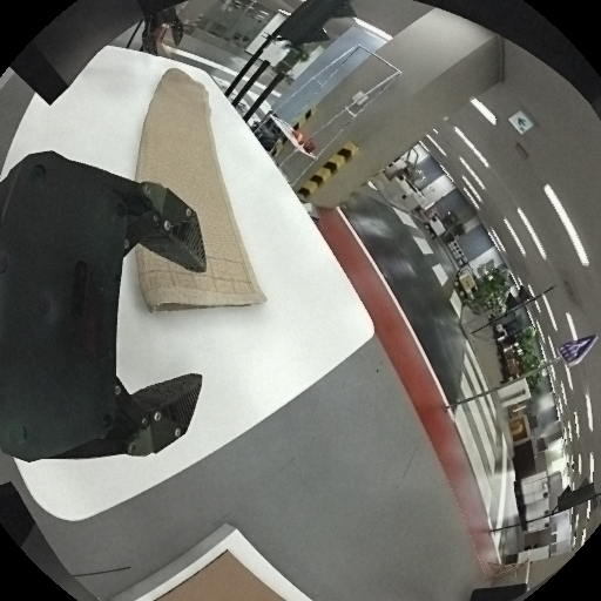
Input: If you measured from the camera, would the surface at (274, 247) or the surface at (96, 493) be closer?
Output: the surface at (96, 493)
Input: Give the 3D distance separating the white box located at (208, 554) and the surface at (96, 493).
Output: 83.8 cm
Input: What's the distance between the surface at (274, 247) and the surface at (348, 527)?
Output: 150.5 cm
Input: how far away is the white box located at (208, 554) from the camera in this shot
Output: 53.1 cm
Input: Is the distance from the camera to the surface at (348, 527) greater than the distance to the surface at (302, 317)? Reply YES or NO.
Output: YES
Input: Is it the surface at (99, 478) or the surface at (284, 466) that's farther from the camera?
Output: the surface at (284, 466)
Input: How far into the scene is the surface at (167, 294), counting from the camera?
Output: 23.2 cm
